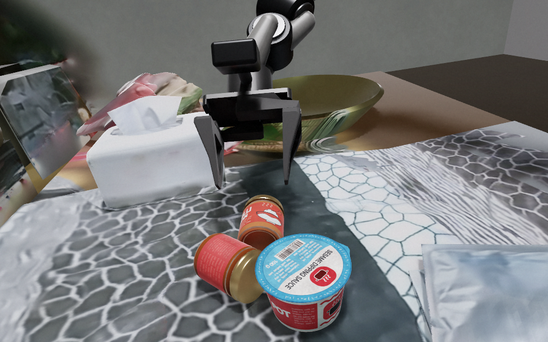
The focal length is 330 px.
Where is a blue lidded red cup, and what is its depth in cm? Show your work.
Pixel: (297, 279)
Endpoints: (286, 326), (313, 234)
Span in pixels = sqrt((313 - 286)^2 + (326 - 234)^2) = 96 px
Real span: about 8.3 cm
Depth = focal length * real span / span in pixels = 330 * 8.3 / 96 = 28.5 cm
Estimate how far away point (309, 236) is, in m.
0.31
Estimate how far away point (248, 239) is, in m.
0.34
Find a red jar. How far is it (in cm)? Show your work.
Pixel: (221, 248)
Endpoints: (209, 283), (232, 237)
Span in pixels = sqrt((232 - 209)^2 + (283 - 237)^2) = 51 px
Real span: about 4.7 cm
Depth = focal length * real span / span in pixels = 330 * 4.7 / 51 = 30.4 cm
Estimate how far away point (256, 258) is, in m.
0.30
